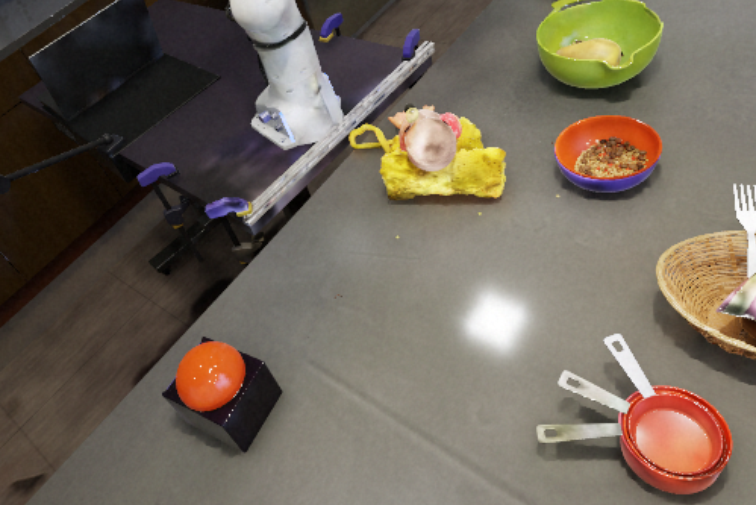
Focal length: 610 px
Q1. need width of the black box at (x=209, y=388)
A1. ~0.135 m.

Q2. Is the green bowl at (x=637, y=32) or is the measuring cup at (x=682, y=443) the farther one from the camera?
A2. The green bowl.

